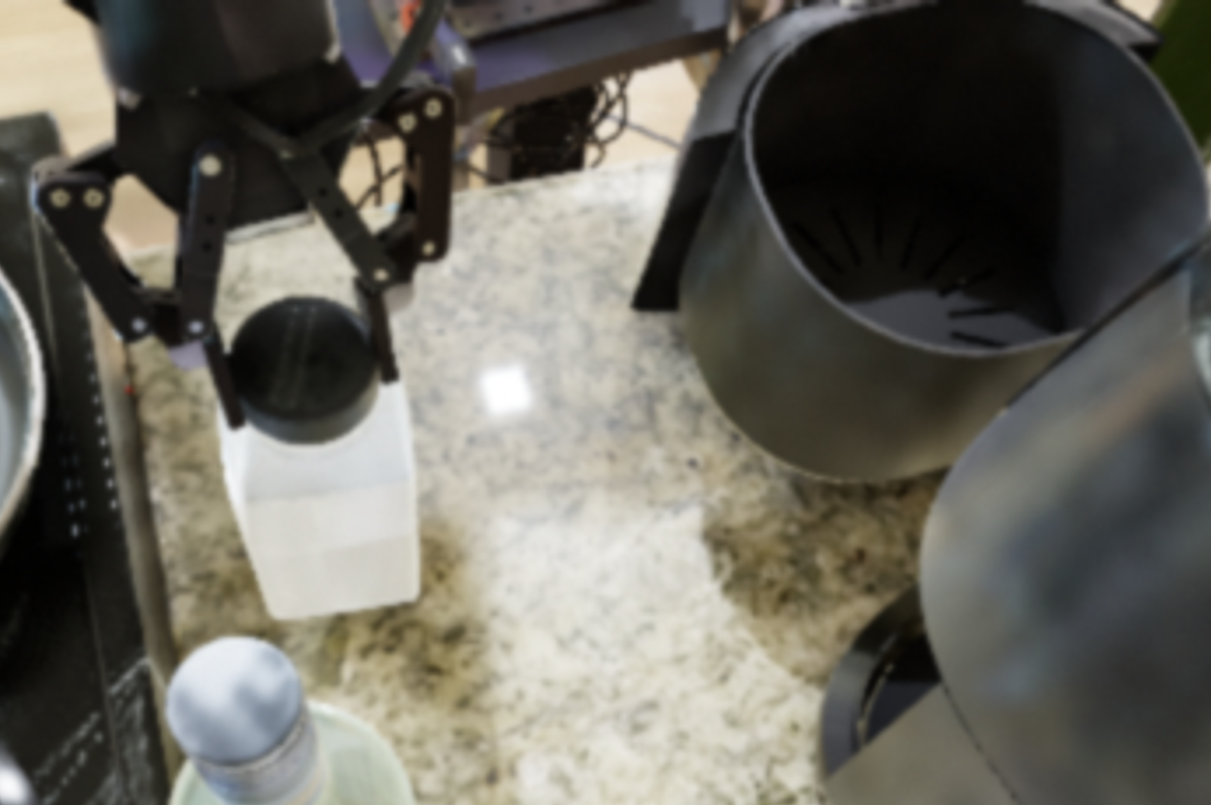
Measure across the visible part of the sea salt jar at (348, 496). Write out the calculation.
True span ≈ 7.1 cm
Edge pixels: (234, 515), (415, 485)
Apparent span = √((415 - 234)² + (515 - 485)²) = 183 px
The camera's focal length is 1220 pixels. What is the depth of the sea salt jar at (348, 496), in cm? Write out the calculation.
Distance = focal length · true span / apparent span = 1220 · 7.1 / 183 = 47.3 cm
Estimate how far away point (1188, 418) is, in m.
0.31
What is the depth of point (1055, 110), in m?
0.63
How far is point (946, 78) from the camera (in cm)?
63.6
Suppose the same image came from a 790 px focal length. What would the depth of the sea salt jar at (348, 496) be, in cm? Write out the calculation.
Distance = focal length · true span / apparent span = 790 · 7.1 / 183 = 30.7 cm
